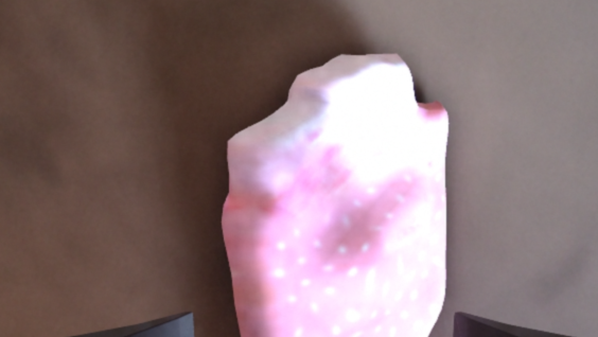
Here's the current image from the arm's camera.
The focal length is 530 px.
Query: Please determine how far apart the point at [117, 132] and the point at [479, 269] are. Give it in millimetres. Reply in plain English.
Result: It comes to 169 millimeters.
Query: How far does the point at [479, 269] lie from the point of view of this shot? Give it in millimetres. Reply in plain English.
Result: Depth: 228 millimeters.
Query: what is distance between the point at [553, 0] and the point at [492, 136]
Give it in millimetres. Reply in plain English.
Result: Estimated: 64 millimeters.
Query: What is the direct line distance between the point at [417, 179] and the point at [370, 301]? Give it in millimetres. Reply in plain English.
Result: Estimated: 52 millimeters.
